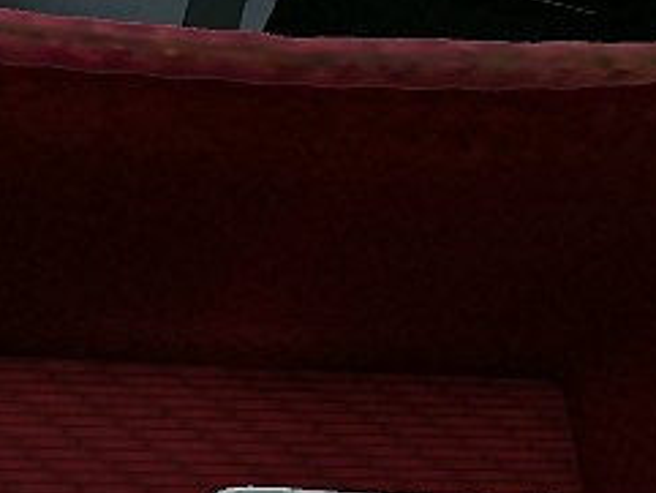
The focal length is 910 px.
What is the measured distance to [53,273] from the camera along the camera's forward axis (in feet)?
0.922

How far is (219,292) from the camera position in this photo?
300mm

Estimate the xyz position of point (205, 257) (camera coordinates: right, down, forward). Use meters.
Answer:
(-0.038, 0.003, 0.281)

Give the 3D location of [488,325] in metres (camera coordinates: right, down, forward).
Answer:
(0.055, 0.028, 0.337)

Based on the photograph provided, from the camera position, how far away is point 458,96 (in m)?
0.234

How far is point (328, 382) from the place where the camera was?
352mm

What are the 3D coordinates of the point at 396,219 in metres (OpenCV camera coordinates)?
(0.019, -0.008, 0.276)

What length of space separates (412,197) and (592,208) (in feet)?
0.185

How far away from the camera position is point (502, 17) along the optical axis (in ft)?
3.001

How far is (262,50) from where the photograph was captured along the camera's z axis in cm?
21.0

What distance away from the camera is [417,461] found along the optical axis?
345 mm

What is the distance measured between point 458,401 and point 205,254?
13.2 centimetres

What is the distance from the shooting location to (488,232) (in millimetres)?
288

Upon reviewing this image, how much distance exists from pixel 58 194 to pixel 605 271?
180 millimetres

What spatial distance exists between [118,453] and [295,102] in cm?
15.7

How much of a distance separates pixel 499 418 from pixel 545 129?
14.7cm

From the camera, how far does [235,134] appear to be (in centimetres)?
23.5

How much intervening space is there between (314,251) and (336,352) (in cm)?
6.9
